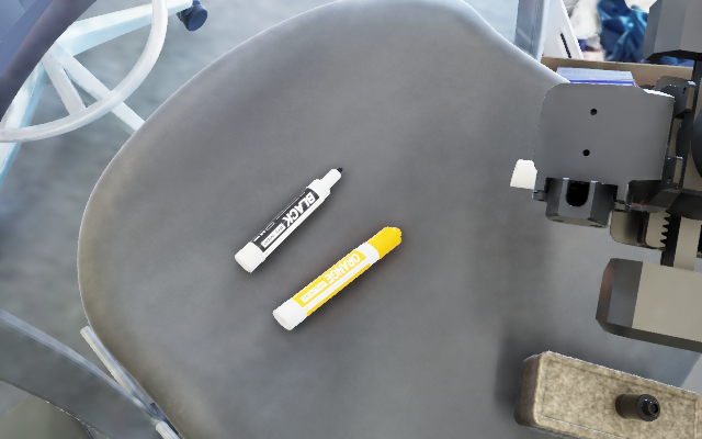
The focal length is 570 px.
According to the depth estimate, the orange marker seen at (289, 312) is 43.9 centimeters from the camera.
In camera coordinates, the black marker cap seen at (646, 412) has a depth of 37.7 centimeters.
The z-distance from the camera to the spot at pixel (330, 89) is 54.2 centimeters.
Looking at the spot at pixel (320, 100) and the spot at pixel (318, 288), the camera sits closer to the spot at pixel (318, 288).
